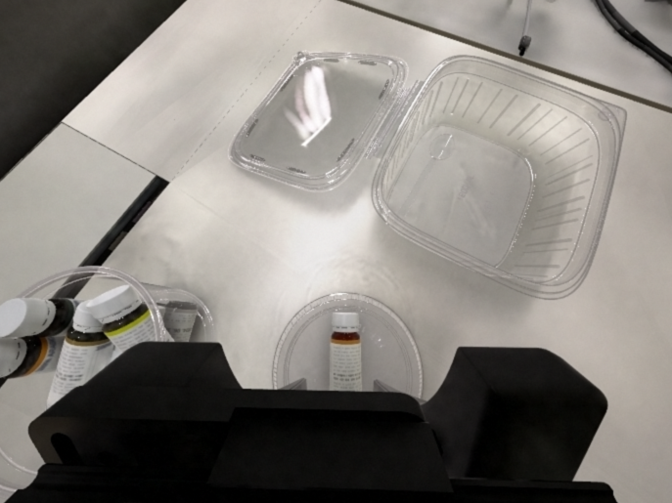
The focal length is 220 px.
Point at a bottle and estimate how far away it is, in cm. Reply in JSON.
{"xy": [350, 346], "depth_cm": 16.3}
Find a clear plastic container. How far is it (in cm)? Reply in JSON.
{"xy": [488, 209], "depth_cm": 21.6}
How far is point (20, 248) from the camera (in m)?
0.220
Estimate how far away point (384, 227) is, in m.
0.215
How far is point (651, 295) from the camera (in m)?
0.192
